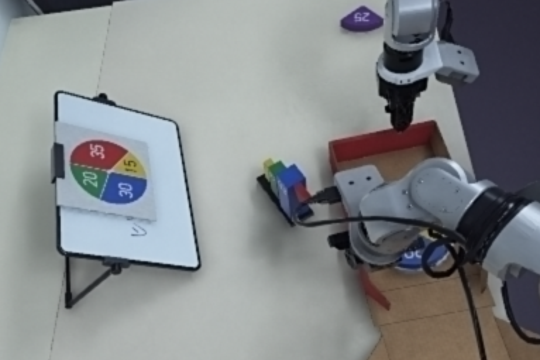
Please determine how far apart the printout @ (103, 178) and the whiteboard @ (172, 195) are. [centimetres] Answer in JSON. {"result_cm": 11.1}
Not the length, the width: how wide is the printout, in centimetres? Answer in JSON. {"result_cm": 14.9}
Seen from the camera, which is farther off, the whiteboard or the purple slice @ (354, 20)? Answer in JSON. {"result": "purple slice"}
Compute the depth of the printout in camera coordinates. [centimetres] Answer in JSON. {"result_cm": 80.3}
